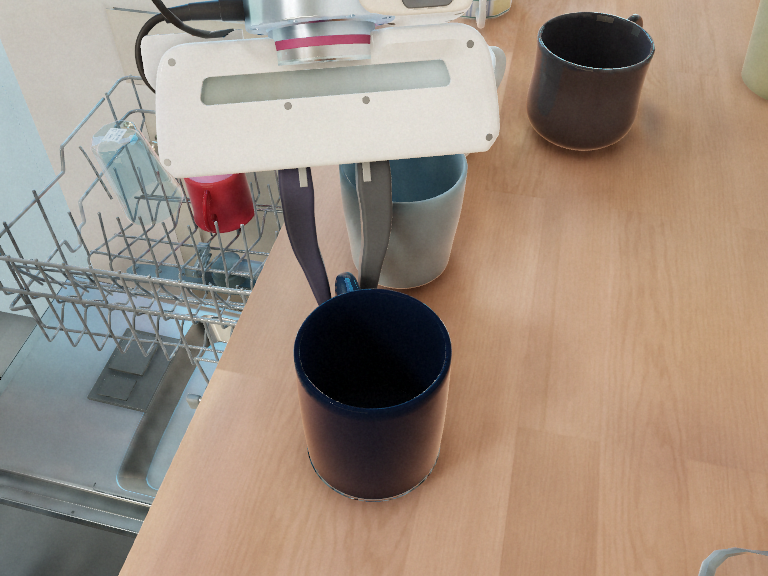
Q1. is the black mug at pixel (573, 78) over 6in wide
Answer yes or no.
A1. No.

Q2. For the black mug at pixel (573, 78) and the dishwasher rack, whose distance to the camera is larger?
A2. The dishwasher rack.

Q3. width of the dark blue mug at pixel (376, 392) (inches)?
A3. 3.2in.

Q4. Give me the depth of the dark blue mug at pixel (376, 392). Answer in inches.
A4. 19.1in.

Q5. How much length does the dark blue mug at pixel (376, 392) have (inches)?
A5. 4.8in.

